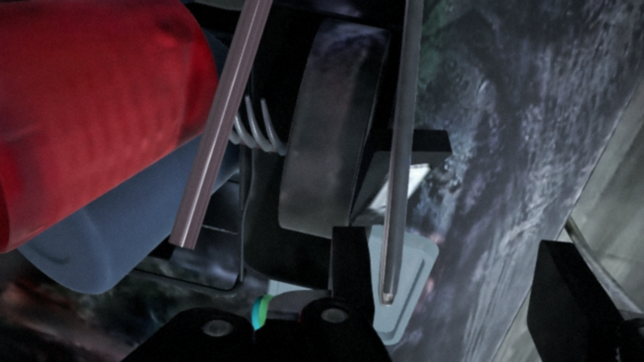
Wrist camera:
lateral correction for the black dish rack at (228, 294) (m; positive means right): -0.079
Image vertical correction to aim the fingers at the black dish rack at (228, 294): down
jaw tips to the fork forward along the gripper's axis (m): 0.118
